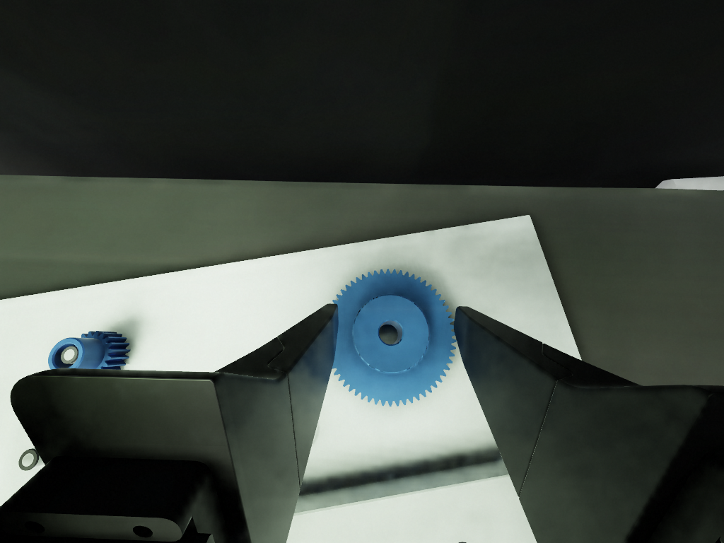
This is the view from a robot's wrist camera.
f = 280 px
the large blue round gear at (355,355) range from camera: 12.7 cm
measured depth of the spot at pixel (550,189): 16.5 cm
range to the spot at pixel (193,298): 14.6 cm
